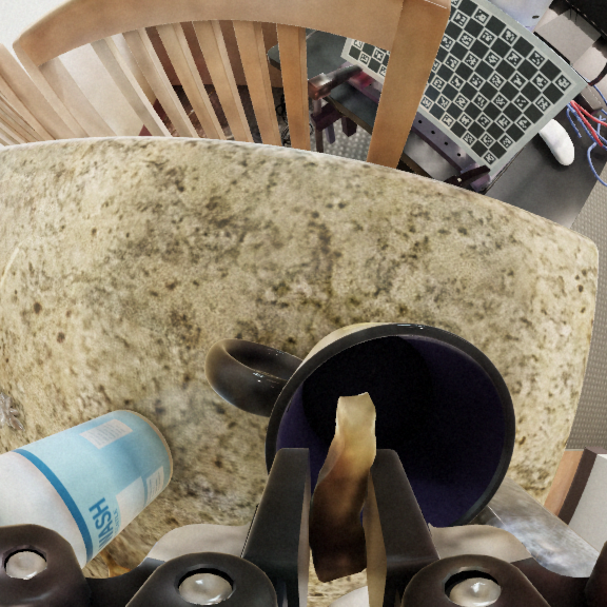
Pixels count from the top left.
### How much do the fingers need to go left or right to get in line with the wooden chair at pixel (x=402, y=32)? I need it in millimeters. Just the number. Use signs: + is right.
46

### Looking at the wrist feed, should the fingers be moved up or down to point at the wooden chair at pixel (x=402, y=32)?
up

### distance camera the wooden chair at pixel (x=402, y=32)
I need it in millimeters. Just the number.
162

